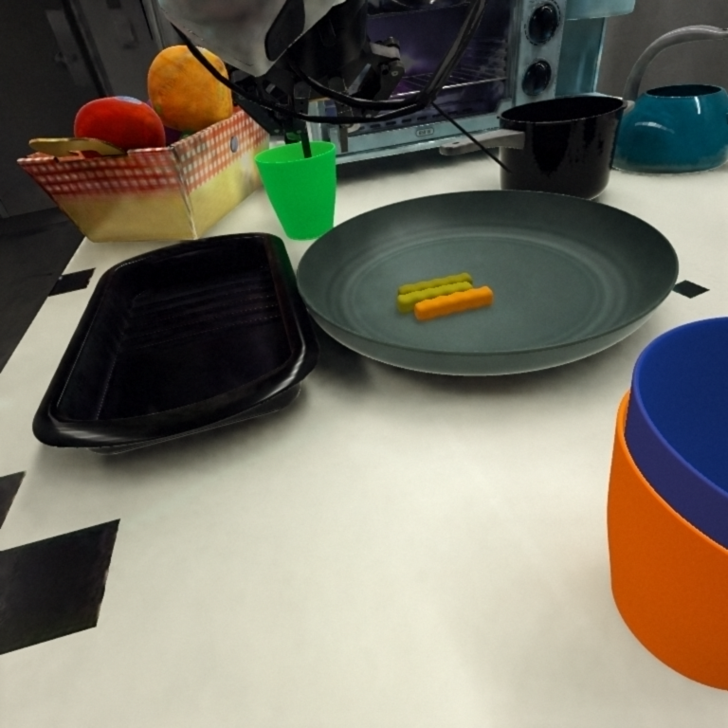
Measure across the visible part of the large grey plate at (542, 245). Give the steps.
Real size ≈ 24.0 cm
Opposite edges: (296, 282), (675, 282)
Size in the image = 675 - 296 = 379 px
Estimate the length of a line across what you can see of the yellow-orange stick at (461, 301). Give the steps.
Real size ≈ 5.4 cm
Opposite edges: (415, 312), (492, 294)
Size in the image = √((492 - 415)² + (312 - 294)²) = 79 px
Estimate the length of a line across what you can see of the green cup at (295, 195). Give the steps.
Real size ≈ 10.1 cm
Opposite edges: (294, 143), (297, 239)
Size in the image = √((297 - 294)² + (239 - 143)²) = 96 px
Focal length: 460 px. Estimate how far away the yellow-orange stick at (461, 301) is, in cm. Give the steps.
Distance from the camera = focal length × real size / size in the image = 460 × 5.4 / 79 = 31.4 cm
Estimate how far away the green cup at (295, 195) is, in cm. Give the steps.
Distance from the camera = focal length × real size / size in the image = 460 × 10.1 / 96 = 48.4 cm
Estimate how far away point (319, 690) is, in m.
0.15
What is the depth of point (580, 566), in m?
0.17
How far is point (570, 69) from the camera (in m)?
0.69
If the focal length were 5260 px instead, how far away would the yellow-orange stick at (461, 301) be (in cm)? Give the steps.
Distance from the camera = focal length × real size / size in the image = 5260 × 5.4 / 79 = 359.5 cm
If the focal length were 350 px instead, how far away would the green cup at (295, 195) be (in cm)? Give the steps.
Distance from the camera = focal length × real size / size in the image = 350 × 10.1 / 96 = 36.8 cm
